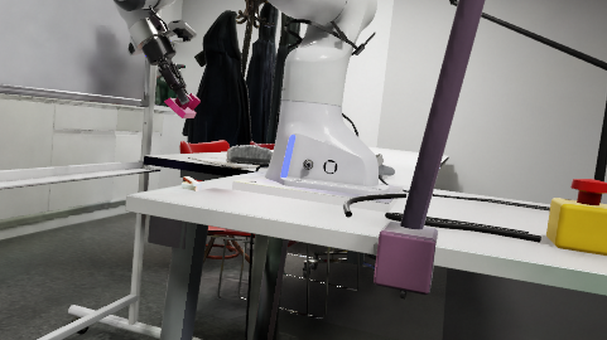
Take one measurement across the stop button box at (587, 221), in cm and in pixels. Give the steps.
True size: about 8.5 cm
Edges: (583, 251), (594, 180)
Size in pixels = sqrt((594 - 583)^2 + (251 - 180)^2) = 72 px
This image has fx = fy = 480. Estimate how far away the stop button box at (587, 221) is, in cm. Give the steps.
Distance from the camera = focal length * true size / size in pixels = 480 * 8.5 / 72 = 56.7 cm
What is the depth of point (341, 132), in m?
0.807
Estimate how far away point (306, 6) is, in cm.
76.7
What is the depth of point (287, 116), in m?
0.825
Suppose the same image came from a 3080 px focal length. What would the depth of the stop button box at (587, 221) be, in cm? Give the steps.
Distance from the camera = focal length * true size / size in pixels = 3080 * 8.5 / 72 = 363.6 cm
